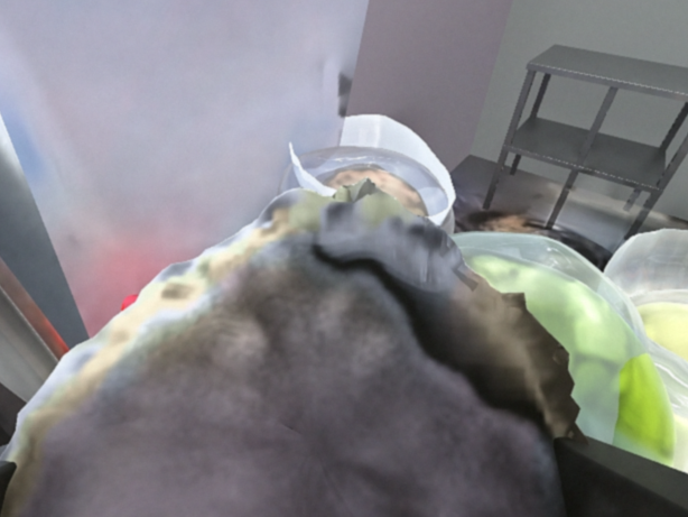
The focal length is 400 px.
> Distance of the spot at column 188, row 367 from camera < 80 mm? Write 1 for yes and 0 for no.
1
> Find the depth of the spot at column 307, row 412.
51 mm.
> Please compute the straight-line distance between the spot at column 403, row 258 and the spot at column 307, row 412.
28 mm.
> depth of the spot at column 277, row 2
304 mm.
